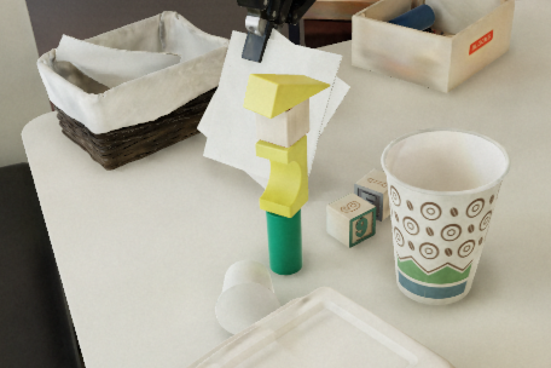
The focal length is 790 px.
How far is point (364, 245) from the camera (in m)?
0.679
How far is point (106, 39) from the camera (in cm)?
88.0
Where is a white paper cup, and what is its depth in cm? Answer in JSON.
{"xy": [434, 243], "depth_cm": 56.7}
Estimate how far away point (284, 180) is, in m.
0.621
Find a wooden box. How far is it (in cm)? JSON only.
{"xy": [419, 55], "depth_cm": 87.2}
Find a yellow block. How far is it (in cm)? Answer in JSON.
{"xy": [291, 182], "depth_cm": 61.8}
